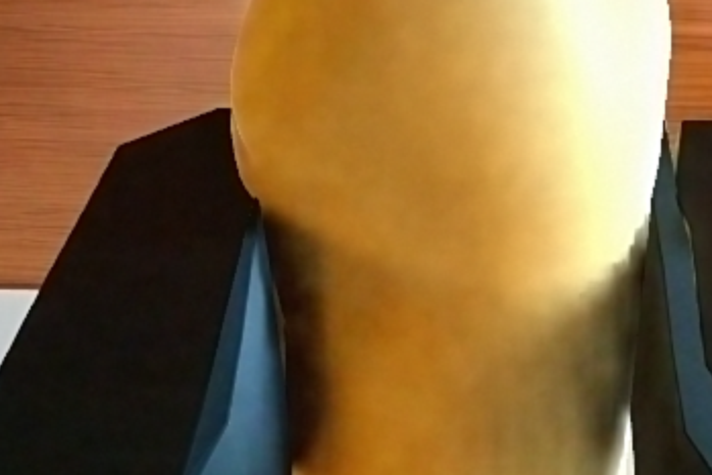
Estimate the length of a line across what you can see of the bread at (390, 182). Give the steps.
Real size ~ 2.6 cm
Edge pixels: (243, 182), (654, 182)
Size in the image = 654 - 243 = 411 px
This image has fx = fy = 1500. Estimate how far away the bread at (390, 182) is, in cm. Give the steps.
Distance from the camera = focal length * real size / size in the image = 1500 * 2.6 / 411 = 9.5 cm
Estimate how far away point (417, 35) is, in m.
0.087
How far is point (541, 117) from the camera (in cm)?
8.7
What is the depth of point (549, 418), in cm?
10.2
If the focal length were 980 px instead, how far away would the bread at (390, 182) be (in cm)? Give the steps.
Distance from the camera = focal length * real size / size in the image = 980 * 2.6 / 411 = 6.2 cm
